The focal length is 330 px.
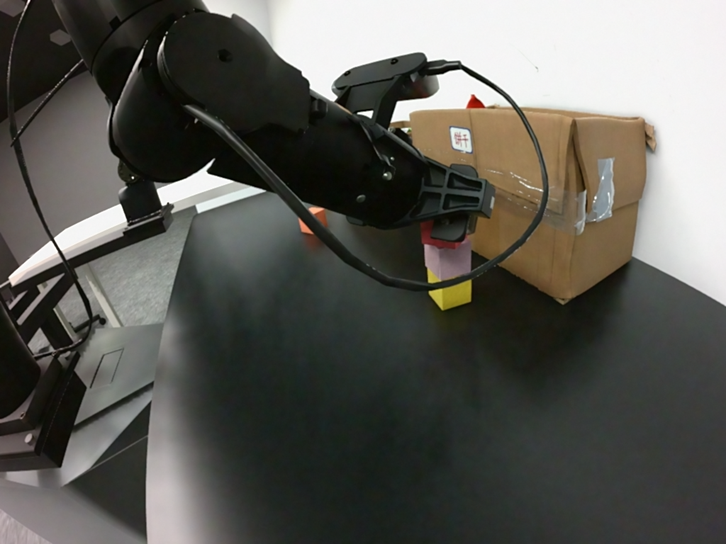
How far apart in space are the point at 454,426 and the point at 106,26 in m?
0.288

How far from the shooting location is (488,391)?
227mm

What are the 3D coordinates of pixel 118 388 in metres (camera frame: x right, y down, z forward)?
(-0.406, 0.193, 0.410)

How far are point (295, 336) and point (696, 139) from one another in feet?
1.667

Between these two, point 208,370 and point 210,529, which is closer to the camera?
point 210,529

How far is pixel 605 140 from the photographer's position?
0.229 metres

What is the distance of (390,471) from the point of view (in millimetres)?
185

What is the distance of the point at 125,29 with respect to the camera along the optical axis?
0.227ft

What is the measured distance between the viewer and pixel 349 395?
24.8 centimetres

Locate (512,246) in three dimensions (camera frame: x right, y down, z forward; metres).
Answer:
(0.071, -0.012, 0.144)

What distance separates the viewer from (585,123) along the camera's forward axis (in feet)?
0.669

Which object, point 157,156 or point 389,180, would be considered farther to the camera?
point 389,180

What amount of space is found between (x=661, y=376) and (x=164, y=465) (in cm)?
41.9

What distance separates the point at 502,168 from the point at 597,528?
0.315 meters

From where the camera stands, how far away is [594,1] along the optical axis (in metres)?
0.236

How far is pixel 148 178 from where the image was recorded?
0.399ft

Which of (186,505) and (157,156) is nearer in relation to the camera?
(157,156)
